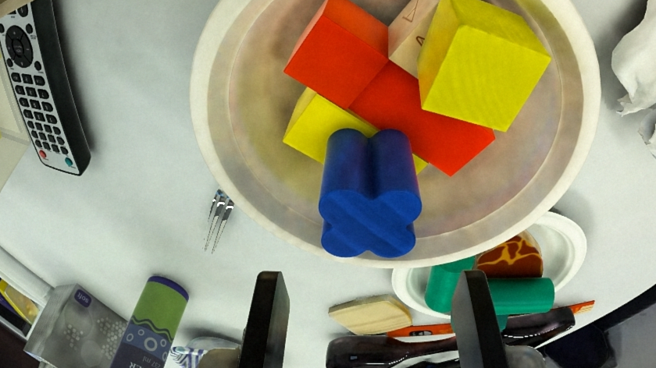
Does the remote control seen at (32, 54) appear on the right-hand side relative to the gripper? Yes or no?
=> No
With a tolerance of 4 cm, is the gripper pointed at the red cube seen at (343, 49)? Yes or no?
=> No
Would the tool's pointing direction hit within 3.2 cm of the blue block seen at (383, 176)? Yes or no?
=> Yes
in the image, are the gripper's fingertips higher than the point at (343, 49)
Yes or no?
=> No
